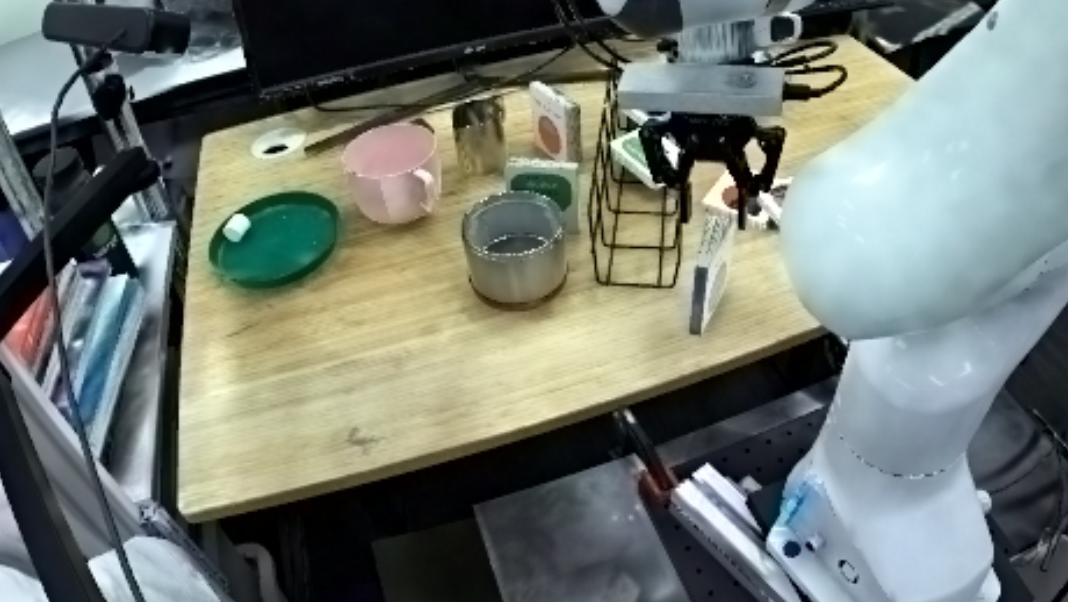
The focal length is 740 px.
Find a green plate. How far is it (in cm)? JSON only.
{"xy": [272, 259], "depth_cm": 91.5}
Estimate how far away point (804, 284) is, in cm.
34.0
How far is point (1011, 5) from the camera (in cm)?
25.4
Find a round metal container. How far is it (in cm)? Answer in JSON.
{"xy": [521, 228], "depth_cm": 88.2}
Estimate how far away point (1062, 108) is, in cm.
23.4
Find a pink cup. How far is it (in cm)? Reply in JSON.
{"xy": [379, 189], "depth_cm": 90.4}
